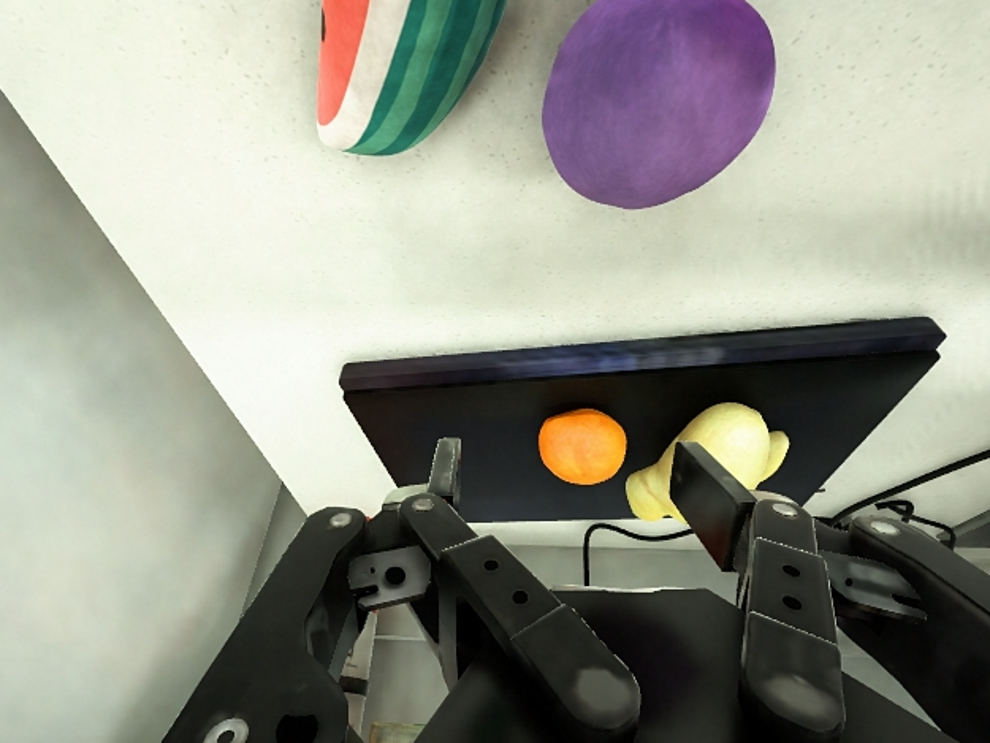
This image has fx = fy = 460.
nearest to gripper (the spot at pixel [989, 41] | the orange plush fruit at [590, 434]) - The orange plush fruit at [590, 434].
the spot at pixel [529, 168] height off gripper centerline, wrist view - Up 0.103 m.
sideways and up-down gripper shift to the spot at pixel [64, 306] - Left 0.293 m, up 0.030 m.
fingertip plane to the spot at pixel [529, 168] - 0.072 m.
the spot at pixel [529, 168] L-R distance from jaws - Left 0.007 m.
